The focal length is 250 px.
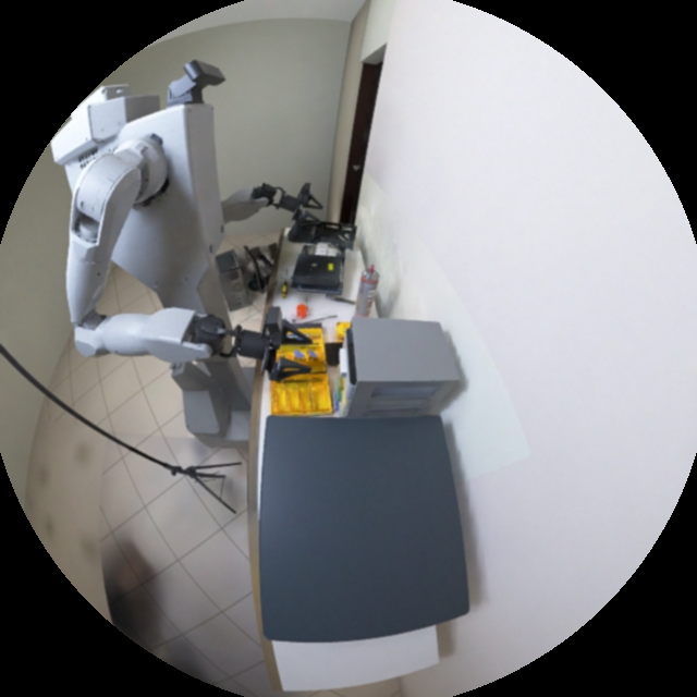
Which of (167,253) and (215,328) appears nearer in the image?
(215,328)

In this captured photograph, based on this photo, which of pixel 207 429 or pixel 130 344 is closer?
pixel 130 344

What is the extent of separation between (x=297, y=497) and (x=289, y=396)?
298mm

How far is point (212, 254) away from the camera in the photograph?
0.577 meters

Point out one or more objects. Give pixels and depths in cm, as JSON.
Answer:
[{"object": "black boxy electronics", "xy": [312, 273], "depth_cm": 81.1}, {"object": "dark flat rectangular slab", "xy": [365, 481], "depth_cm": 38.1}]

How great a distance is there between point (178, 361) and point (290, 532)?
0.403 m

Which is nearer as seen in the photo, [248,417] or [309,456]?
[309,456]

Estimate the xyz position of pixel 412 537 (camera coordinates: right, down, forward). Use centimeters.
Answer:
(10.5, 31.2, 32.3)

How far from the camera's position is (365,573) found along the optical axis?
0.279 m

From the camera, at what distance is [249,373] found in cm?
152.9

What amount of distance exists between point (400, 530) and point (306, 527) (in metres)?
0.152

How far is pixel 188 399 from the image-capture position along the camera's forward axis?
3.762 ft

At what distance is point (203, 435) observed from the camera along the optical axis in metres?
1.167

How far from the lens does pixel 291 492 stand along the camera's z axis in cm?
35.4

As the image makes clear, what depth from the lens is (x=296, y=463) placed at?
1.273 ft

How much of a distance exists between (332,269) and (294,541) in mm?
787

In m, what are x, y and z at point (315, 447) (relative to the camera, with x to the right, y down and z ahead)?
(-0.058, 0.172, 0.411)

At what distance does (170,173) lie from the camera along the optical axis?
0.348 m
